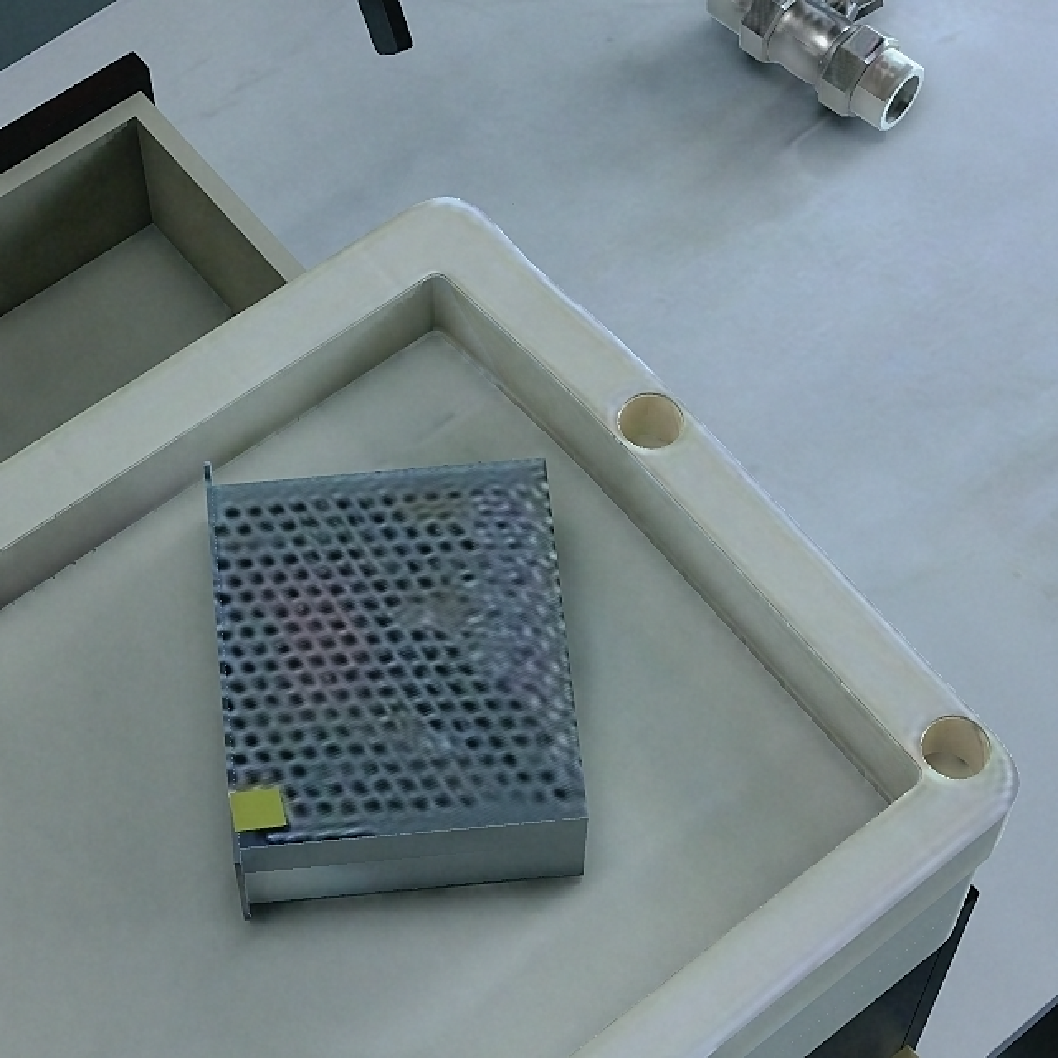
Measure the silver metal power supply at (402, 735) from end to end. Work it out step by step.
Actual size ≈ 11.3 cm
Edges: (383, 471), (414, 890)
Size in the image = √((414 − 383)² + (890 − 471)²) = 420 px
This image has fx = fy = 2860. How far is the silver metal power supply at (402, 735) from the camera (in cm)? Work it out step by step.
Distance = focal length × actual size / size in the image = 2860 × 11.3 / 420 = 76.9 cm
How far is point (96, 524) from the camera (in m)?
0.805
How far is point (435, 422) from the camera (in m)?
0.835
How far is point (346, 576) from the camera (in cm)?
76.1
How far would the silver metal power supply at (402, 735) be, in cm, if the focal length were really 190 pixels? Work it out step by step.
Distance = focal length × actual size / size in the image = 190 × 11.3 / 420 = 5.1 cm
